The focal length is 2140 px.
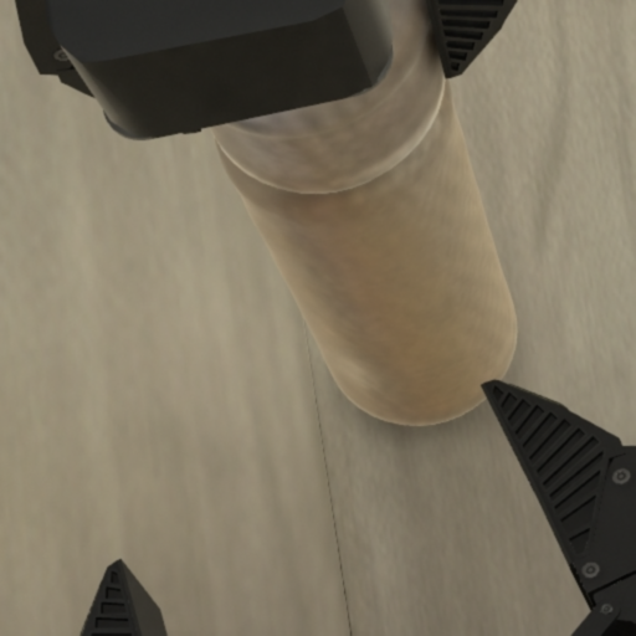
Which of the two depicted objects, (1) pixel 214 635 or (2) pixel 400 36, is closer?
(2) pixel 400 36

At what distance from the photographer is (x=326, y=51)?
1.038 feet

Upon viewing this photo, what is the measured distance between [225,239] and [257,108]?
446 mm

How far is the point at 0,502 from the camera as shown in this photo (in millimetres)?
752

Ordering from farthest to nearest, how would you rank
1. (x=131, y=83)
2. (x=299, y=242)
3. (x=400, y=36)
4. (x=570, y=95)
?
(x=570, y=95) → (x=299, y=242) → (x=400, y=36) → (x=131, y=83)

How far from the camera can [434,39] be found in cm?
53.8

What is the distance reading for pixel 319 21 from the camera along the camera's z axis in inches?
12.13

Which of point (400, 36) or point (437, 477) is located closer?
point (400, 36)

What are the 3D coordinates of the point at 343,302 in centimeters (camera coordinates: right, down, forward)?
(0.7, -0.4, 60.9)

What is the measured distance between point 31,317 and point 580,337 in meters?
0.20

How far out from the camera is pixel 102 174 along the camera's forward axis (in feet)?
2.61

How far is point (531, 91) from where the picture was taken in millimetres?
775

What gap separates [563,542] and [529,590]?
0.17 meters

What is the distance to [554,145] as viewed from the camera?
2.510ft

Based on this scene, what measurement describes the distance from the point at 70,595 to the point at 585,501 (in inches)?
9.89

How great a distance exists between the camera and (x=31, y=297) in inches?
30.78

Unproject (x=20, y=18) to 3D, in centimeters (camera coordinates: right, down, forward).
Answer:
(-6.9, -6.9, 49.3)
